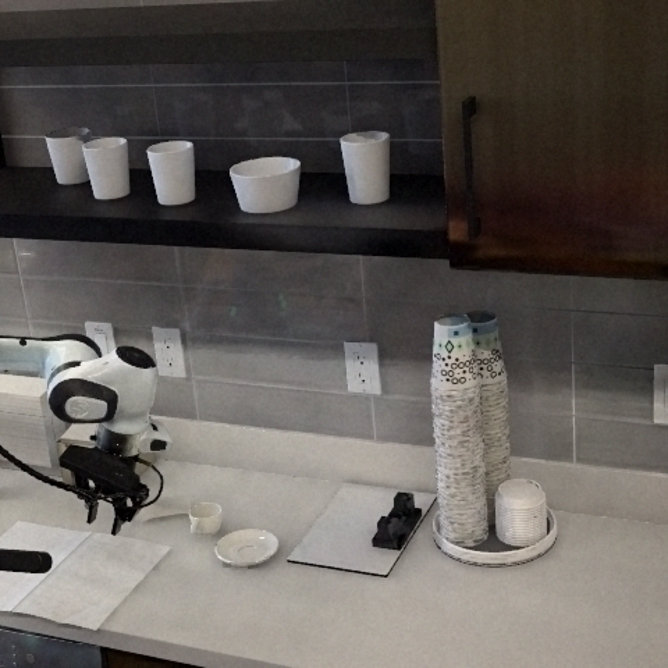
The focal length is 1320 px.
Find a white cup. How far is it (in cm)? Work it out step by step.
Location: (106, 176)
Edge pixels: (89, 172), (127, 164)
Apparent span = sqrt((127 - 89)^2 + (172 - 164)^2) = 39 px
Actual span ≈ 7.3 cm
Distance from the camera = focal length * actual span / apparent span = 1320 * 7.3 / 39 = 247.1 cm
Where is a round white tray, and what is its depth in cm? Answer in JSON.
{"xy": [484, 553], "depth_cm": 235.8}
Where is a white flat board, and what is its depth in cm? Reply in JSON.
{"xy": [350, 528], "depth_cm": 253.2}
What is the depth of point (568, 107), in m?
1.902
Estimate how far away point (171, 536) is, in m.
2.587
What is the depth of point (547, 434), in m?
2.479
